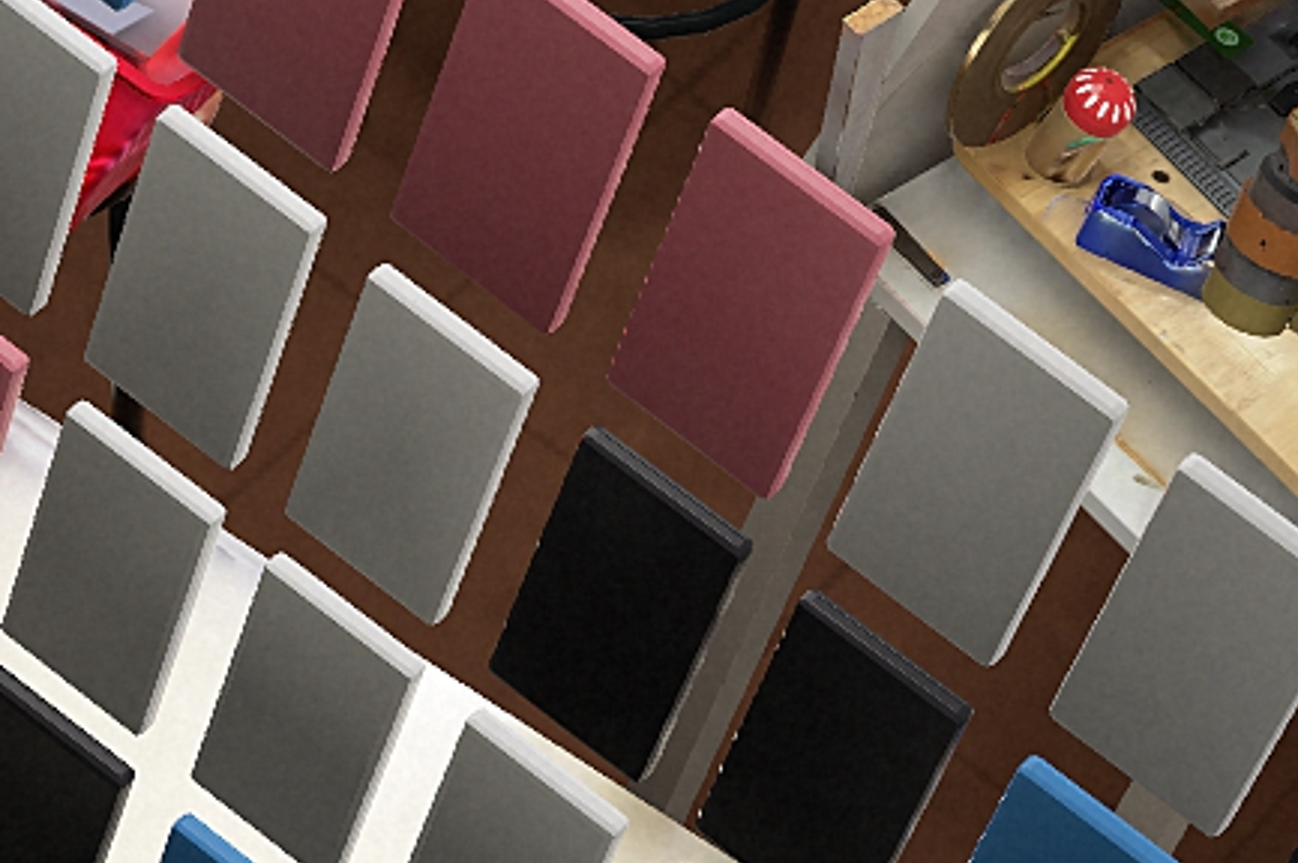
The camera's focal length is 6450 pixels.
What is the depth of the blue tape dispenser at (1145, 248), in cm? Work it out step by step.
Physical size ≈ 5.3 cm
Edges: (1135, 272), (1166, 204)
Size in pixels = √((1166 - 1135)² + (272 - 204)²) = 75 px
Depth = focal length · physical size / size in pixels = 6450 · 5.3 / 75 = 455.8 cm
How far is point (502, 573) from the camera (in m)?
5.217
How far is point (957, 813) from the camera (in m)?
5.202
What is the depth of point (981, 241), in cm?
461.1
